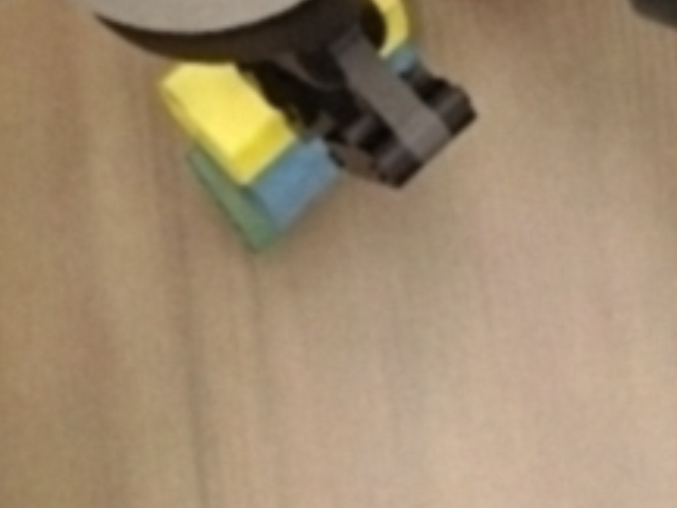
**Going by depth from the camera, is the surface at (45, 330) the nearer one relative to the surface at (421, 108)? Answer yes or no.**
no

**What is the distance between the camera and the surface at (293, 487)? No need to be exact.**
The surface at (293, 487) appears at a camera distance of 0.74 m.

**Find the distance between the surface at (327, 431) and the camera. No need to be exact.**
Seen from the camera, the surface at (327, 431) lies at a depth of 0.74 m.

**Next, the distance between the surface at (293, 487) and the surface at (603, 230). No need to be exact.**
The distance from the surface at (293, 487) to the surface at (603, 230) is 0.12 m.

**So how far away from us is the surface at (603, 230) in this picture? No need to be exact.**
The surface at (603, 230) is at a depth of 0.75 m.

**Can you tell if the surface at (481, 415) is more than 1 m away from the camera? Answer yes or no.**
no

